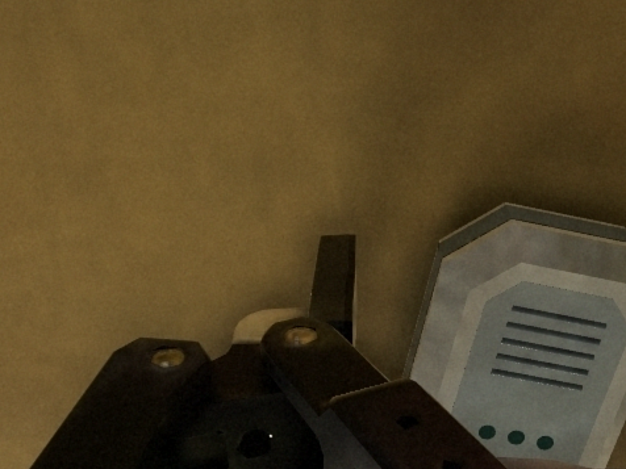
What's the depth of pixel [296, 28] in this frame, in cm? 16 centimeters
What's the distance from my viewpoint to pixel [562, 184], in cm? 17 centimeters
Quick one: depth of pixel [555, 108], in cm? 16 centimeters
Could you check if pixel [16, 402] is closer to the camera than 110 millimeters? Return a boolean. False
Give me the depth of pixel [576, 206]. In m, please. 0.17 meters
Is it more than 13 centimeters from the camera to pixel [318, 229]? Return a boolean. True
